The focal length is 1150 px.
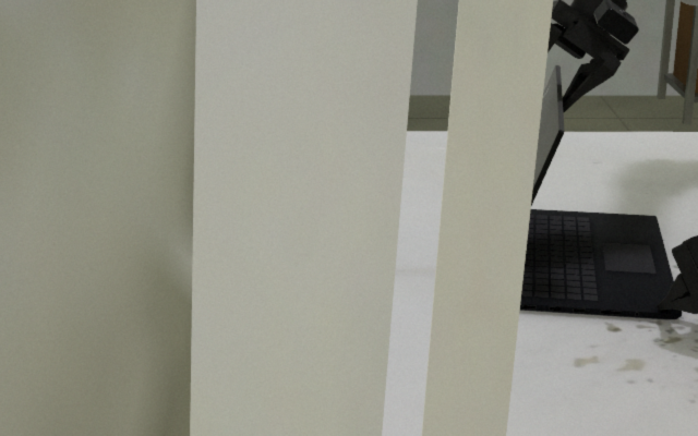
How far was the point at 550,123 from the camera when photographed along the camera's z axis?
1.295m

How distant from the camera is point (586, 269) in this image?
136.1 centimetres

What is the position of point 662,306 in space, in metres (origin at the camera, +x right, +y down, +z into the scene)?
(0.338, 0.096, 1.244)

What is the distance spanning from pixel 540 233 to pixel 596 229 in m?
0.076

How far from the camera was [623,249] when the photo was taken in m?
1.421

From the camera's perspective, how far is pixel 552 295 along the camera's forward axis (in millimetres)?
1290

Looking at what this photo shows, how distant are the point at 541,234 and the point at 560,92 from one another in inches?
8.06

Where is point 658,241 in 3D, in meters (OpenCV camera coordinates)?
(0.388, 0.029, 1.446)

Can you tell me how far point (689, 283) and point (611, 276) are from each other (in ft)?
0.545

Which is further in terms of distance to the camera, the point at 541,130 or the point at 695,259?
the point at 541,130

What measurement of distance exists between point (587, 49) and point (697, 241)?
26.4cm

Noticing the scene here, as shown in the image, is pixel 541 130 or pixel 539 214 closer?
pixel 541 130

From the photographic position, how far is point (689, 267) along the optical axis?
1179 millimetres

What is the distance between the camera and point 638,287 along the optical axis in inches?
51.70

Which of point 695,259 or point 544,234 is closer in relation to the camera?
point 695,259

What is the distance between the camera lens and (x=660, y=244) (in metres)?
1.435

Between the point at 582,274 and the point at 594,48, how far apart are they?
261 millimetres

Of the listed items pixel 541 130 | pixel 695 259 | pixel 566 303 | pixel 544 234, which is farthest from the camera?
pixel 544 234

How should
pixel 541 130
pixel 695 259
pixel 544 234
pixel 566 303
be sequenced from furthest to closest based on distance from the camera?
1. pixel 544 234
2. pixel 541 130
3. pixel 566 303
4. pixel 695 259

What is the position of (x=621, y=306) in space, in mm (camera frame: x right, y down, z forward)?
(298, 97, 1264)

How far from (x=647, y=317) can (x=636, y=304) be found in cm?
2.2

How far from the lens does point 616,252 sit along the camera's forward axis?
1.411 meters

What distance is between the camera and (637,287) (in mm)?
1313
